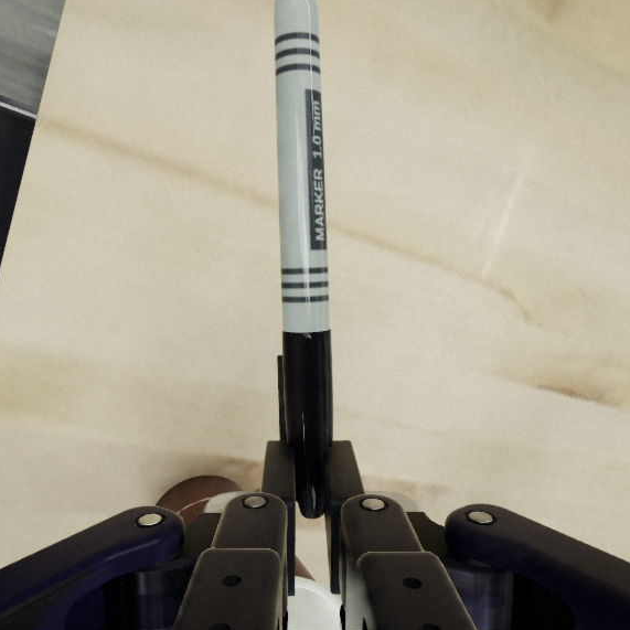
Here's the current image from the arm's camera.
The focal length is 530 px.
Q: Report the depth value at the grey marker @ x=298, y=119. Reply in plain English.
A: Close to 12.7 cm.
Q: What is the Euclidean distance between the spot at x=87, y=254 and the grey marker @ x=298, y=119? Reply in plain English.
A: Best guess: 16.1 cm.
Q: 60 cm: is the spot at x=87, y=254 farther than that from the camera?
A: nope
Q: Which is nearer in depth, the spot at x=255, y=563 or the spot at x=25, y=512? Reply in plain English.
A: The spot at x=255, y=563, it seems.
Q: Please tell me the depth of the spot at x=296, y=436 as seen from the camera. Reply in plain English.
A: Maybe 13.6 cm.
